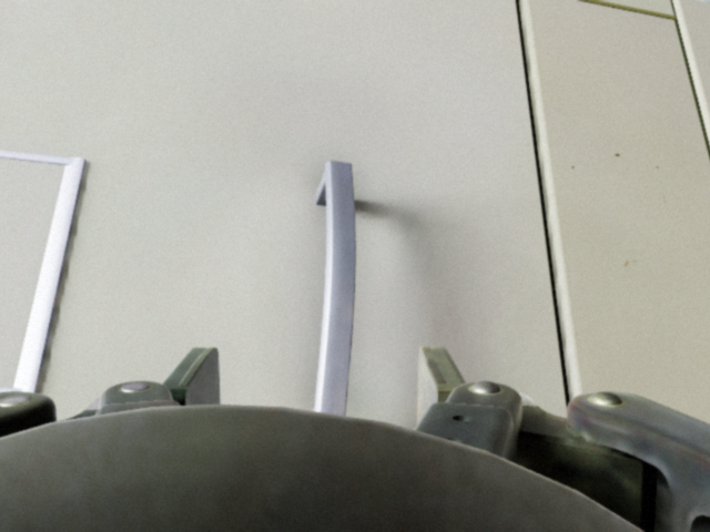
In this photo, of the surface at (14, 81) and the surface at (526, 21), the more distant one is the surface at (526, 21).
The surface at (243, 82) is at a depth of 11.2 inches.
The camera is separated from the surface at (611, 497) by 4.4 inches.
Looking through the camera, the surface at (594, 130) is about 12.6 inches away.
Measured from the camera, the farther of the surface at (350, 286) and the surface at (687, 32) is the surface at (687, 32).
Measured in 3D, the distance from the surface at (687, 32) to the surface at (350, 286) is 9.9 inches.
